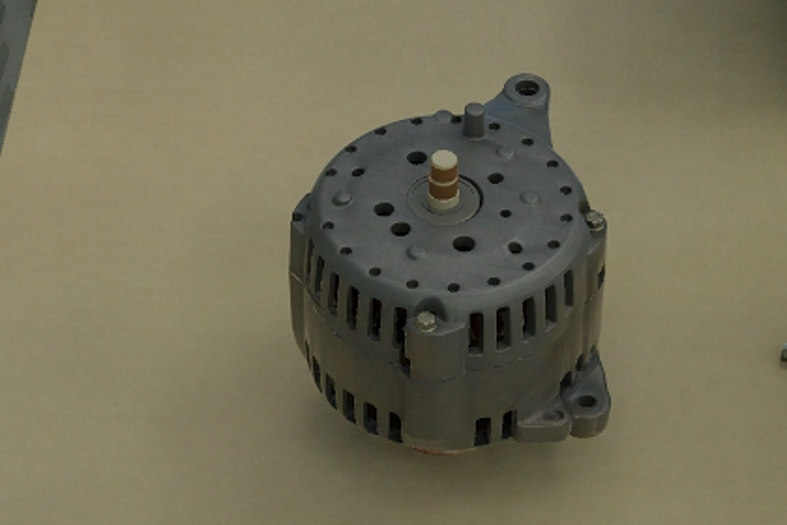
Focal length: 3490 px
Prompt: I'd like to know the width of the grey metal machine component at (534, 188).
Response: 0.14 metres.

